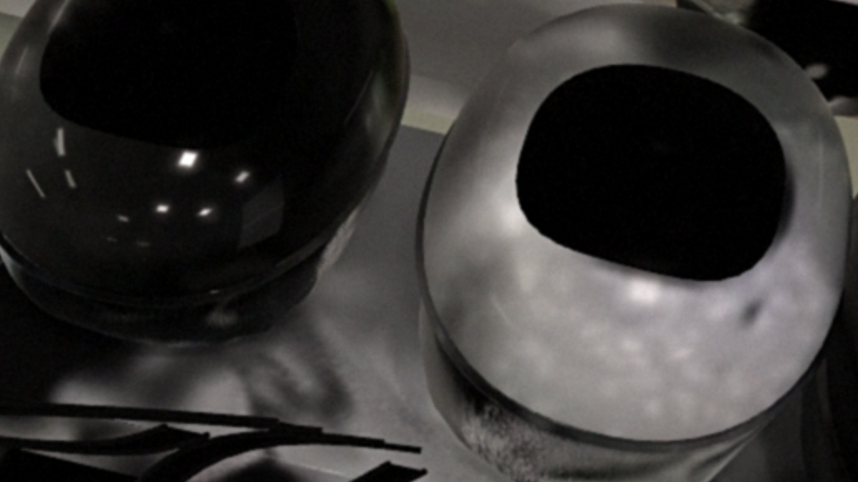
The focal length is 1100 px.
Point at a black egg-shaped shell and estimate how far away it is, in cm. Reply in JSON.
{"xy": [170, 130], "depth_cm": 74.6}
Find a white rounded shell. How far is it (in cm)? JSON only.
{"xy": [682, 158], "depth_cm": 71.4}
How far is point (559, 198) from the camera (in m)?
0.703
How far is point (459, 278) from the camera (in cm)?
72.1
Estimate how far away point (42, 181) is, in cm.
74.6
